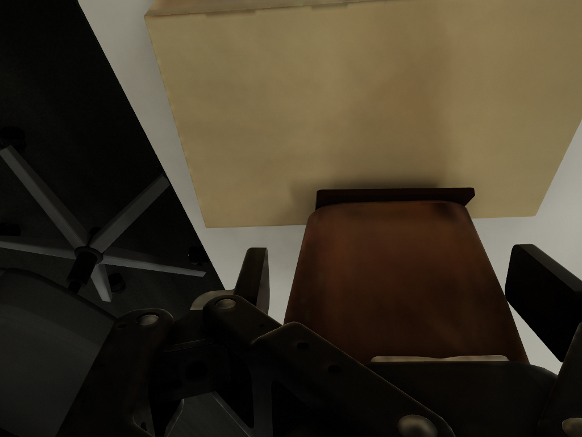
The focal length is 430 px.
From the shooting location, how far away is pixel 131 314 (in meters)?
0.11

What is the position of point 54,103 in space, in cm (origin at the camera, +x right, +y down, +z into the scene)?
(-57.6, -28.1, 105.5)

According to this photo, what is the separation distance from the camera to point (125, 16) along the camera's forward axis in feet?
0.58

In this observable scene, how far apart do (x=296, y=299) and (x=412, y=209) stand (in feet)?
0.16

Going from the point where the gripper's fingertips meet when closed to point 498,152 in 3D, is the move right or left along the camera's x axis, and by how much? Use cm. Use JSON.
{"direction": "right", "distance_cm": 3.8}

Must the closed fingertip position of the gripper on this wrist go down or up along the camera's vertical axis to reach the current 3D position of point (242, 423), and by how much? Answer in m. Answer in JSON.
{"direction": "down", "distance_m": 0.035}

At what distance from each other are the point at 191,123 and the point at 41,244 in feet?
4.24

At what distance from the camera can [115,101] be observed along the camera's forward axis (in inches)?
41.28

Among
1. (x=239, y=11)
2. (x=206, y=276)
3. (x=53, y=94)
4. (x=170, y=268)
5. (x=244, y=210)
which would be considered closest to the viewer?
(x=239, y=11)

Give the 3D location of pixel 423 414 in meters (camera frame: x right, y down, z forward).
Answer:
(0.021, 0.031, 0.069)

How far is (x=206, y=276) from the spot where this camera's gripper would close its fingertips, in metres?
1.42

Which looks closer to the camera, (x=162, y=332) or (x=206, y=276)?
(x=162, y=332)

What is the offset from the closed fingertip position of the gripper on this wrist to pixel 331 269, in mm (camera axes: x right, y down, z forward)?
(-22, 2, -30)

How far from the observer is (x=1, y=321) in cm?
77.3

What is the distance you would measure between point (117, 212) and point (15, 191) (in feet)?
0.95

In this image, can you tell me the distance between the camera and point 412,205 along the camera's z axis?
0.15m

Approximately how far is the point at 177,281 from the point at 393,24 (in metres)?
1.53

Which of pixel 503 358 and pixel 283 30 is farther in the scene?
pixel 283 30

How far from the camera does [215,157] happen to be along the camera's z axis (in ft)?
0.51

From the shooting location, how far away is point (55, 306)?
2.791 feet

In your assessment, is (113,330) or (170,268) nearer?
(113,330)

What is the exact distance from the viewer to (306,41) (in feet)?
0.41

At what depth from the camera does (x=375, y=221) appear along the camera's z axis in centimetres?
14.5

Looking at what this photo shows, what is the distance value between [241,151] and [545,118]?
10.2 centimetres

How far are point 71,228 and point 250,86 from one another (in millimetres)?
1179

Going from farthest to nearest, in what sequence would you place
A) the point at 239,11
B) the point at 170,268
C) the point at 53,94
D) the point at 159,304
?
the point at 159,304, the point at 170,268, the point at 53,94, the point at 239,11

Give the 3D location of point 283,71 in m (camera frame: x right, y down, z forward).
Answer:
(-0.002, -0.045, 0.132)
